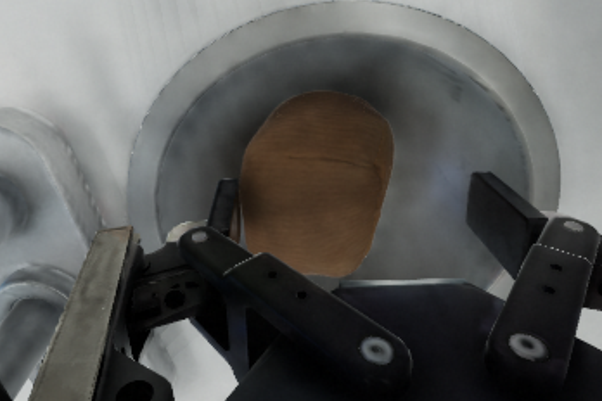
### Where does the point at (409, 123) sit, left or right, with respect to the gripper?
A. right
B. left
A. right

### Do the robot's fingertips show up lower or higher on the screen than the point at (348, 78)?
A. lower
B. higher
A. lower

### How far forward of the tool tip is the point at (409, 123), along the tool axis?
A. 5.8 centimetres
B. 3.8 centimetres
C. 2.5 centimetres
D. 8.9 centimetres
B. 3.8 centimetres

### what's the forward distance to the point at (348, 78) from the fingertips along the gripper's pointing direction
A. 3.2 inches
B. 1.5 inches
B. 1.5 inches

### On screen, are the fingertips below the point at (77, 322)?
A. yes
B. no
B. no

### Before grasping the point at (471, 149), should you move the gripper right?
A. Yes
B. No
A. Yes

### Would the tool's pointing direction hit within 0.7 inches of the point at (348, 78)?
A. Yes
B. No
B. No

